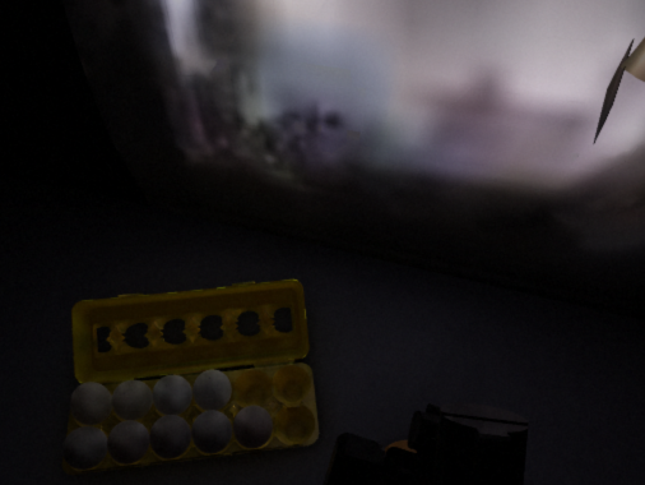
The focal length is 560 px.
- Is the egg at (172, 393) or the surface at (597, 331) the nearer one?
A. the surface at (597, 331)
B. the egg at (172, 393)
- B
- How far into the scene is the surface at (158, 414), counting from the camera?
A. 61.7 centimeters
B. 202.0 centimeters
C. 111.6 centimeters
- A
- Estimate how far from the lens the surface at (566, 360) is.
A. 67.1 centimeters
B. 130.7 centimeters
- A
- I'm wondering how far the surface at (474, 295) is from the egg at (172, 393).
A. 14.5 centimeters
B. 38.7 centimeters
C. 63.3 centimeters
D. 23.7 centimeters
- B
